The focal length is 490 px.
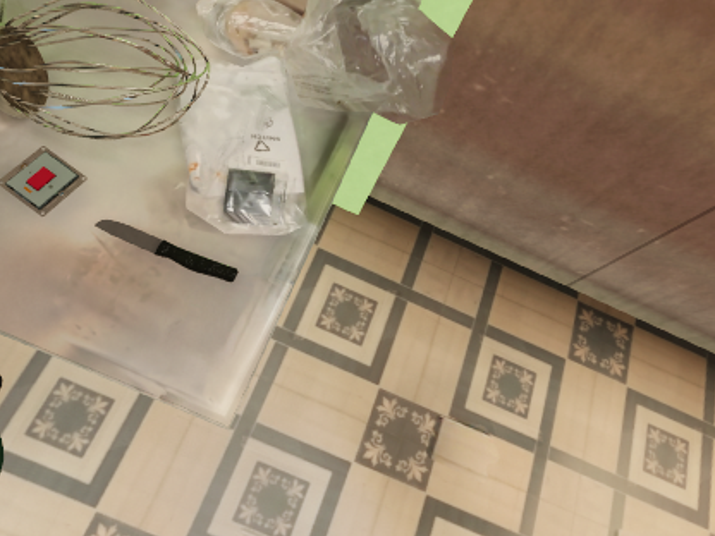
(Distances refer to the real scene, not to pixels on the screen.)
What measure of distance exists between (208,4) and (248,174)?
1.109ft

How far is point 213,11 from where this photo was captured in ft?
2.76

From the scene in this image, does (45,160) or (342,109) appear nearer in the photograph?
(45,160)

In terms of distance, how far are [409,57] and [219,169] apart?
353mm

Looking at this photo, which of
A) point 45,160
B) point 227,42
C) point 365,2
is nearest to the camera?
point 45,160

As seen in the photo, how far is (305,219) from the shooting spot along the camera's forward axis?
0.78 metres

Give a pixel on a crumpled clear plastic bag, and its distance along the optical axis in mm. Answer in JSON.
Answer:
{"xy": [385, 74], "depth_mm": 820}

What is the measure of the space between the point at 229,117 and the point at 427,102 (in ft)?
1.07

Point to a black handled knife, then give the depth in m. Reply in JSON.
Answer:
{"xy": [193, 263], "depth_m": 0.701}

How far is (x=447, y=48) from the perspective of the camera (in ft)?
2.75

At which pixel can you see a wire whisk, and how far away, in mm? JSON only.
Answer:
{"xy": [14, 88], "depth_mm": 681}

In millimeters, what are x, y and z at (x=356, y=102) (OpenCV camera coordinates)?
(-3, -285, 857)

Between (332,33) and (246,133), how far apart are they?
0.21 m

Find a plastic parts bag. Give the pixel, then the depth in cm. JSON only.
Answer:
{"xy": [226, 167], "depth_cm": 78.0}

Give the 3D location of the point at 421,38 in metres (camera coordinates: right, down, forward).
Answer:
(0.102, -0.369, 0.810)

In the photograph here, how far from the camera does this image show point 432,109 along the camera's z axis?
2.752 ft

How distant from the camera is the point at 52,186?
681 mm

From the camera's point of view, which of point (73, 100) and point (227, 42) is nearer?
point (73, 100)

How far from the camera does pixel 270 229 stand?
0.76 meters

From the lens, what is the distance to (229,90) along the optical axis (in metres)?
0.81

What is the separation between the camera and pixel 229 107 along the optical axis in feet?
2.64
